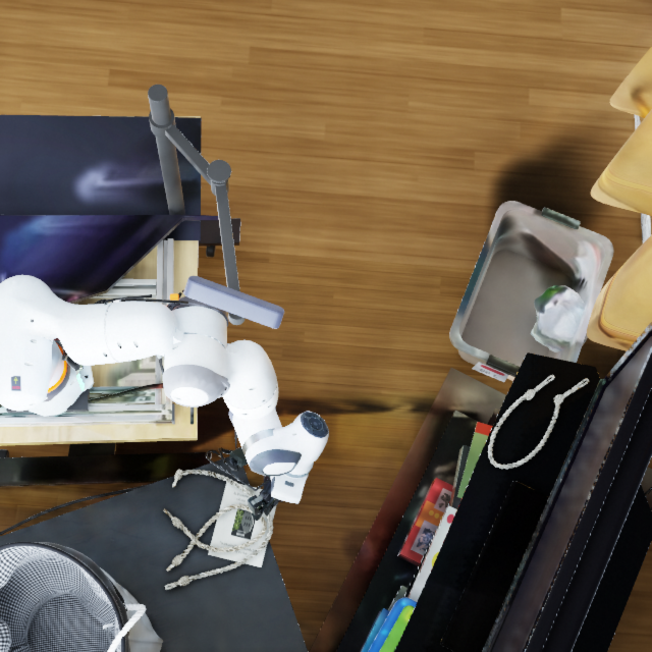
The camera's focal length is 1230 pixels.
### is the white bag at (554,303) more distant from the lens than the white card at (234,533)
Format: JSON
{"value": true}

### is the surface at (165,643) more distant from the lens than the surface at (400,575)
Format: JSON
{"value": false}

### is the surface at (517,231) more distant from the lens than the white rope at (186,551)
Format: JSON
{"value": true}

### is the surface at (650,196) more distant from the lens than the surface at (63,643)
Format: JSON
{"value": true}

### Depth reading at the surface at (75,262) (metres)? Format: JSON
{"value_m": 2.7}

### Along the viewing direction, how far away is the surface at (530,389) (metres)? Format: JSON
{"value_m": 2.9}

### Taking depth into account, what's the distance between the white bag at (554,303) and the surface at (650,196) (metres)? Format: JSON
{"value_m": 0.4}

